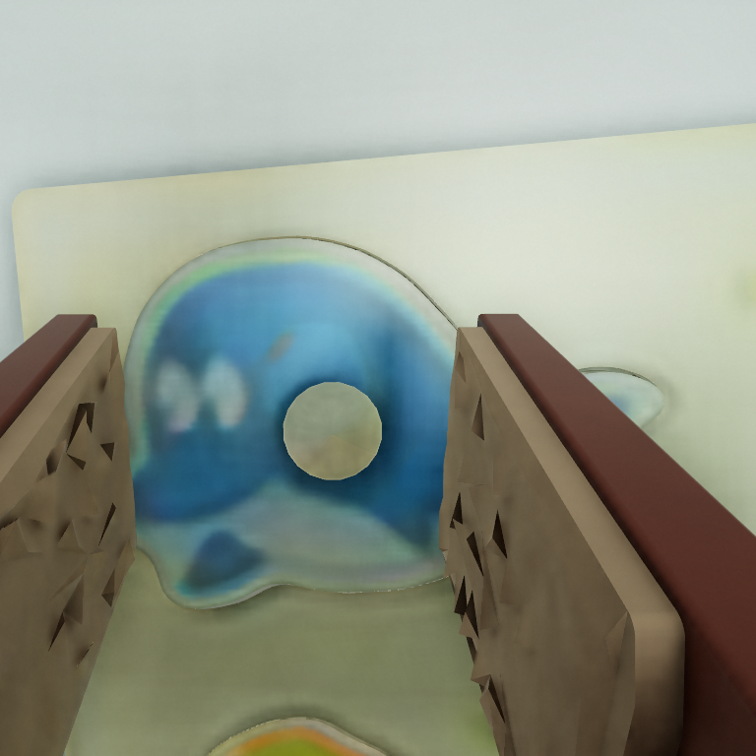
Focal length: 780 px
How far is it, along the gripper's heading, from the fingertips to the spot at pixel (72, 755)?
I'd say 0.02 m.
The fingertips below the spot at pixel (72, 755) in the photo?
No.
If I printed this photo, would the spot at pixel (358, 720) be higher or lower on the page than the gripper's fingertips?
The spot at pixel (358, 720) is lower in the photo.
